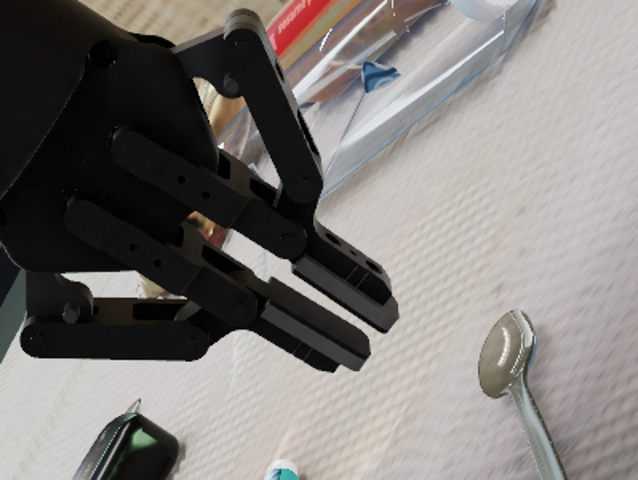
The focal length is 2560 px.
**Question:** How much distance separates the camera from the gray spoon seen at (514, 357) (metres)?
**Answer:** 0.891 m.

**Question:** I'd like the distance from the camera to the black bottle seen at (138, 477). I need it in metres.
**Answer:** 1.229 m.

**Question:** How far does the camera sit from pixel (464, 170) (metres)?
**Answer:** 1.082 m.

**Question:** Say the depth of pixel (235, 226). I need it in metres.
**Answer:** 0.793 m.

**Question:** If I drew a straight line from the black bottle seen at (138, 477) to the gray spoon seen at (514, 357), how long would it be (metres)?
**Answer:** 0.379 m.

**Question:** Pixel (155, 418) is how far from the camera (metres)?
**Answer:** 1.336 m.

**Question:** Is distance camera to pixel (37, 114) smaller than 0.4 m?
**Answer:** Nope.

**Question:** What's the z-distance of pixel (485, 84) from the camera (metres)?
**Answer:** 1.128 m.

